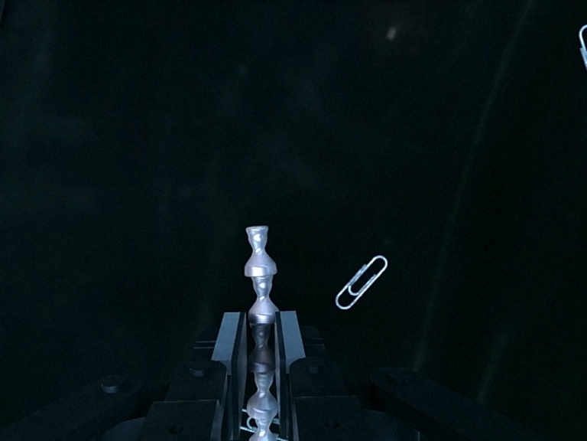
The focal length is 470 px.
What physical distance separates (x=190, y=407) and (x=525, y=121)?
0.161 m

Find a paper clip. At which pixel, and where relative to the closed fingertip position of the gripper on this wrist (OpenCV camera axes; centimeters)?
(366, 287), offset (4.0, -1.4, 3.9)

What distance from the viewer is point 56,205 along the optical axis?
6.95 inches

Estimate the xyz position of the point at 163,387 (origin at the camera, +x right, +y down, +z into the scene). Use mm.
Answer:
(-31, 40, 112)

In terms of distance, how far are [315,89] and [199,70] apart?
0.141ft

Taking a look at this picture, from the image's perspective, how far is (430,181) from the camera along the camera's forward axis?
0.600ft

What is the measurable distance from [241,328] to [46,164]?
3.94 inches

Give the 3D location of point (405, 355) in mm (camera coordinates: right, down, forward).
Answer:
(47, 56, 195)

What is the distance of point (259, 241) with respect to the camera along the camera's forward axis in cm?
14.8

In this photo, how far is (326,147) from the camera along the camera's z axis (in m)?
0.178

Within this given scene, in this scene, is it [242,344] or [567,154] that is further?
[567,154]

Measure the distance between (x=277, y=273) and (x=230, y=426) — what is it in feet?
0.255

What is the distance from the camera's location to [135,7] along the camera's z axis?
166 millimetres

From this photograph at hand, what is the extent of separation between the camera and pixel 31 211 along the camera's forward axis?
17.6 cm

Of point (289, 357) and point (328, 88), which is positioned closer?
point (289, 357)

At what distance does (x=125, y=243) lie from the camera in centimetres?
18.0

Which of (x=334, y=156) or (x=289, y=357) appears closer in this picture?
(x=289, y=357)

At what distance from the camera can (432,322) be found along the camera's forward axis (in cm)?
19.3
